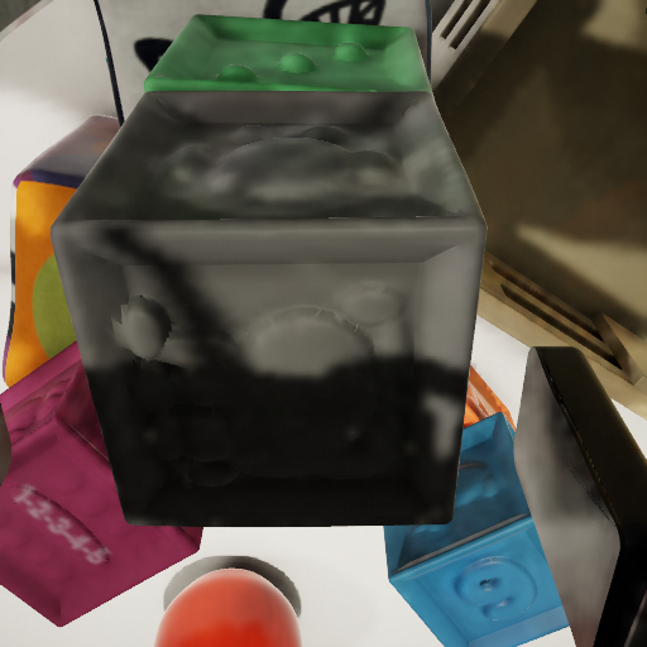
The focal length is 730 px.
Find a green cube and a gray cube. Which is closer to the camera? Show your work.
Green cube: pixel (248, 65), depth ≈ 15.7 cm
Gray cube: pixel (335, 326), depth ≈ 10.1 cm
Comparison: 10.1 < 15.7
Closer to the camera: gray cube
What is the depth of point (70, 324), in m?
0.219
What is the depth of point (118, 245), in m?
0.091
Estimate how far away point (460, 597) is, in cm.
24.3
